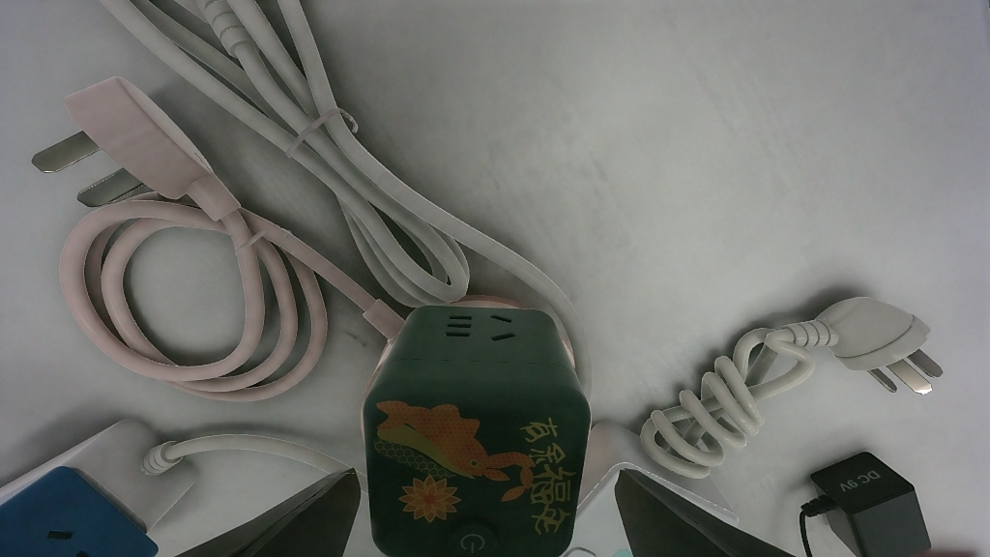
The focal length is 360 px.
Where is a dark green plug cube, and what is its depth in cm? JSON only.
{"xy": [478, 464], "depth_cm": 9.0}
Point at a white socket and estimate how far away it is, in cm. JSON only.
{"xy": [139, 450], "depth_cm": 17.9}
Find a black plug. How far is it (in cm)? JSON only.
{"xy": [859, 502], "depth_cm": 18.8}
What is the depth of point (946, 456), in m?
0.209
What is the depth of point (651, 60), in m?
0.142
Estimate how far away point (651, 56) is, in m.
0.141
